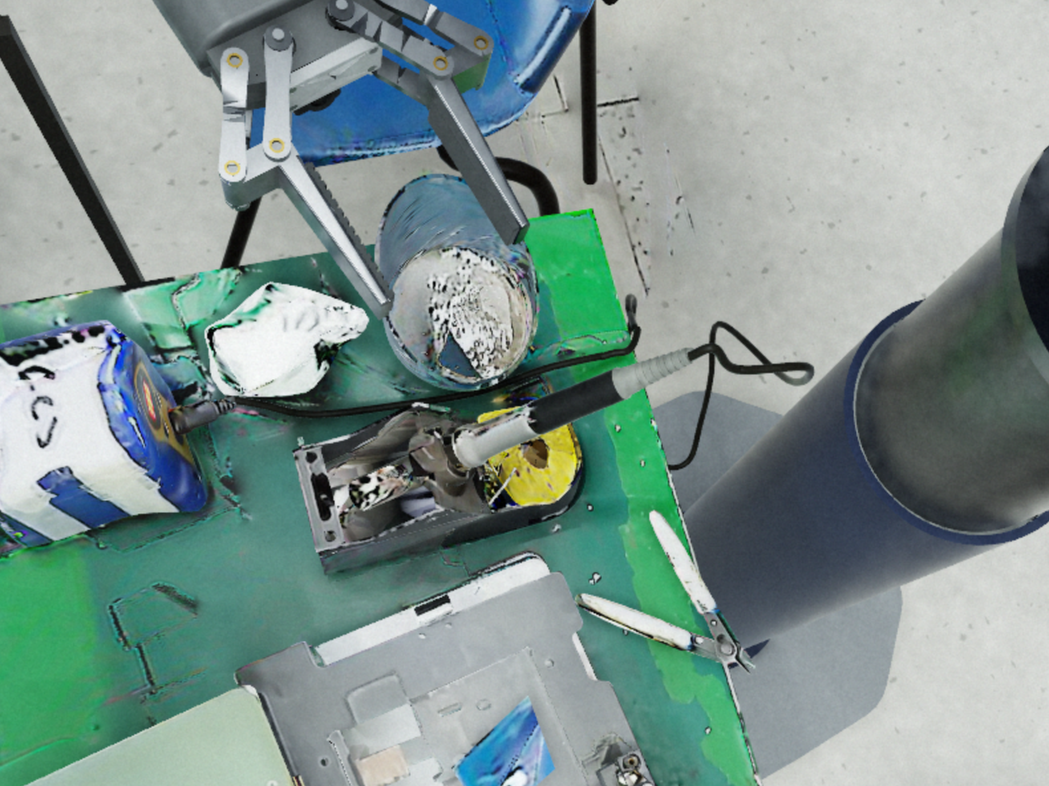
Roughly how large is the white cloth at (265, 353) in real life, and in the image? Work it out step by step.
Physical size: about 9.5 cm
Endpoints: (219, 388), (337, 299)
Size in the image = sqrt((337 - 219)^2 + (388 - 299)^2) = 148 px
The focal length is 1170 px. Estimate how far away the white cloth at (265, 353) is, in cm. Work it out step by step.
Distance = focal length * physical size / size in the image = 1170 * 9.5 / 148 = 75.1 cm
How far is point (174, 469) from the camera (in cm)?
68.7
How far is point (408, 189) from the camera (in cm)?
58.4
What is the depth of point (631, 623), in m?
0.74
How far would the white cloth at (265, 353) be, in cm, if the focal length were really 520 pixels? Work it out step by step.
Distance = focal length * physical size / size in the image = 520 * 9.5 / 148 = 33.4 cm
